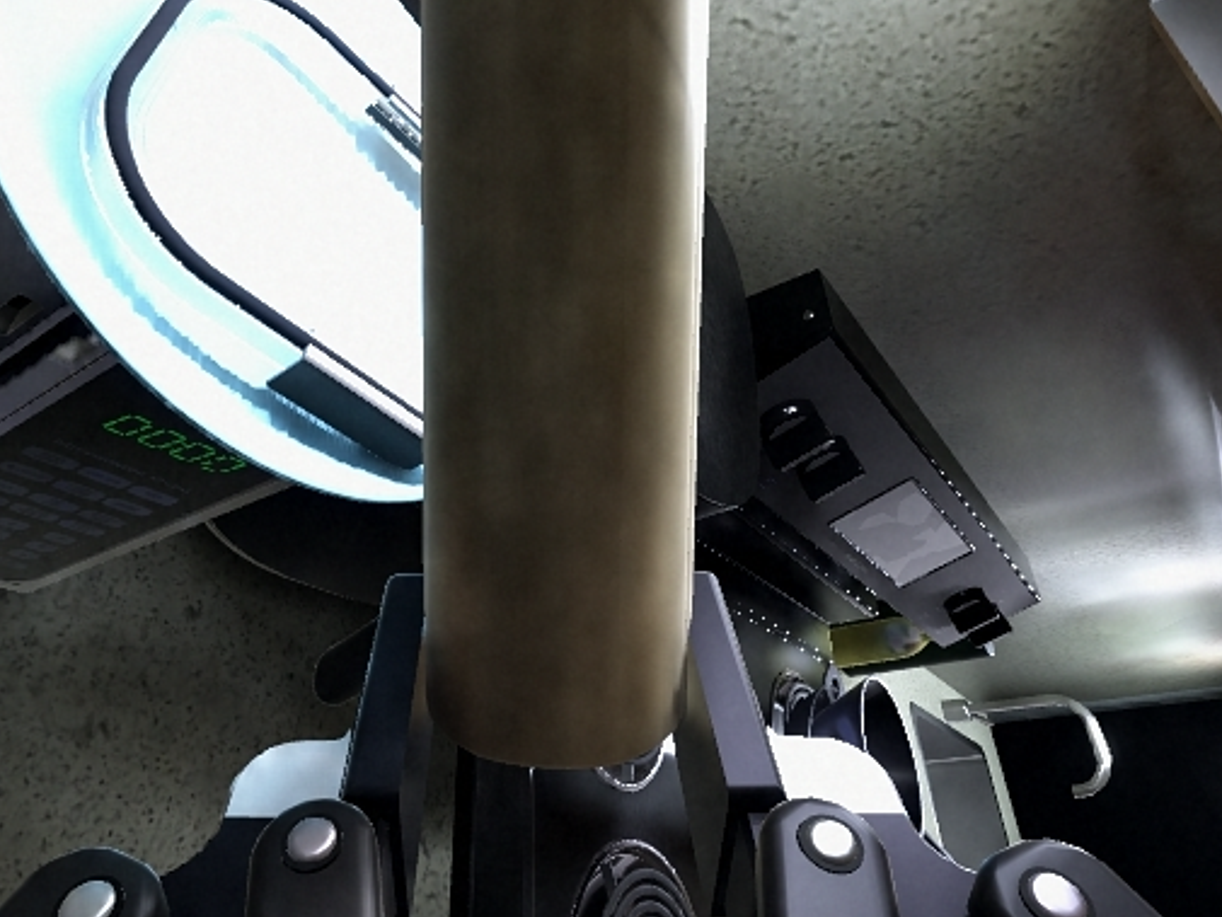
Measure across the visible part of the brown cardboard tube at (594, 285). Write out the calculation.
Physical span ≈ 3.3 cm
Endpoints: (421, 285), (701, 285)
Span in the image = 701 - 421 = 280 px
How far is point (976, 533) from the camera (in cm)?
91.9
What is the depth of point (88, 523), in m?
0.328
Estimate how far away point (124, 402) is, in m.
0.251
